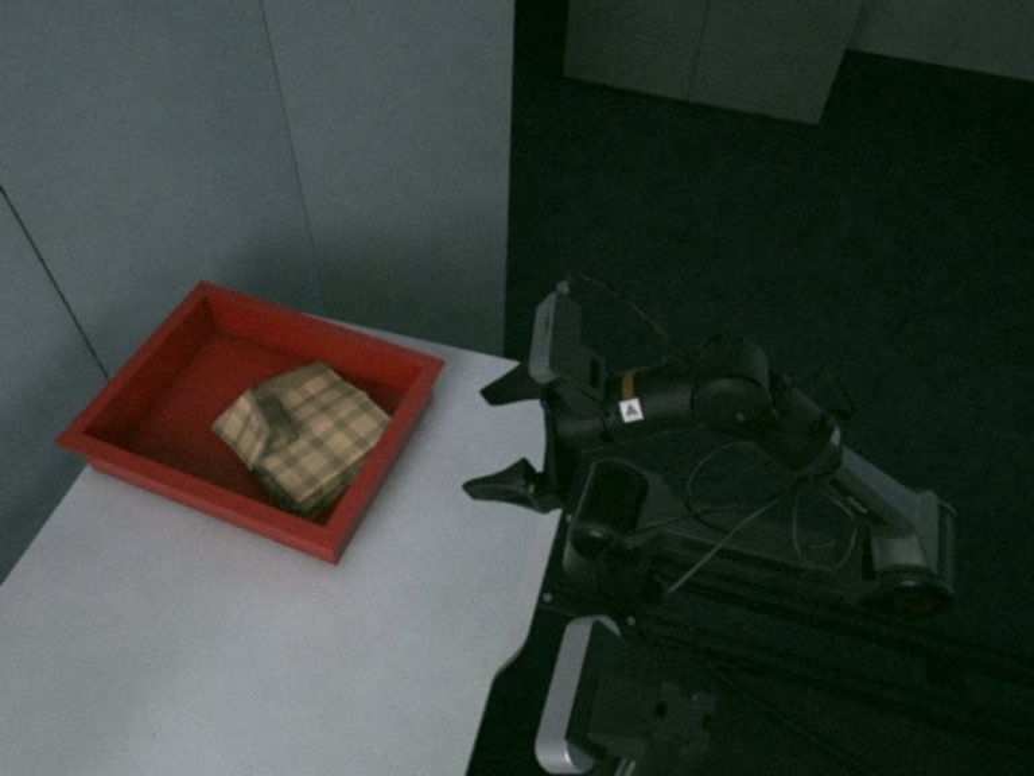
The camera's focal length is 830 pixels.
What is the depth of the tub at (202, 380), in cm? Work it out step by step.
Physical span ≈ 29.9 cm
Opposite edges: (206, 514), (287, 308)
Span in the image = √((287 - 206)² + (514 - 308)²) = 221 px
Depth = focal length × physical span / span in the image = 830 × 29.9 / 221 = 112.3 cm
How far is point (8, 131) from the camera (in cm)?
93.3
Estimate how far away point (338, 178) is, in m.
1.386
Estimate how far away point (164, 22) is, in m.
1.018
